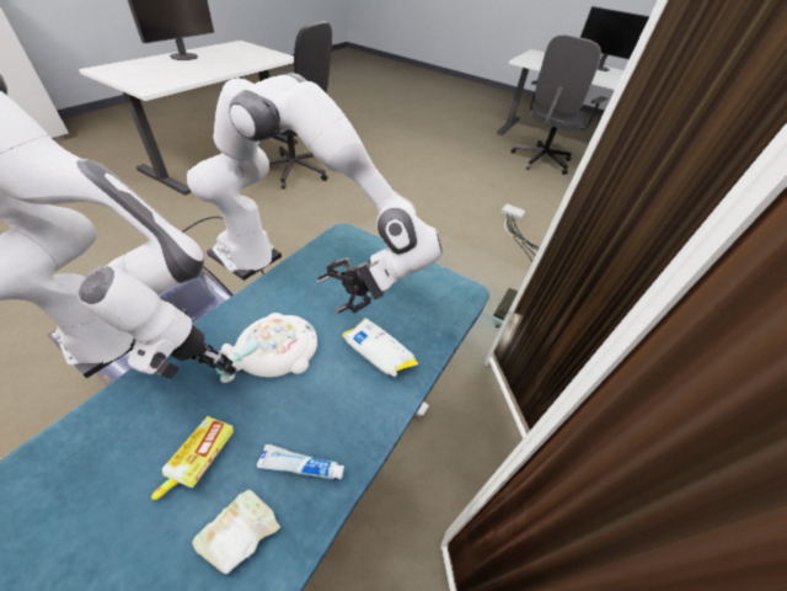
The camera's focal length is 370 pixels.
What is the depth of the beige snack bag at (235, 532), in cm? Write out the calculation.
True size ≈ 10.4 cm
Endpoints: (219, 514), (254, 552)
Apparent size = √((254 - 219)² + (552 - 514)²) = 52 px
Distance = focal length × true size / apparent size = 370 × 10.4 / 52 = 74.0 cm
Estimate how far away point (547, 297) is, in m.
1.406
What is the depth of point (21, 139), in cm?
55.2
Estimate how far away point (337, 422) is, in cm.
94.2
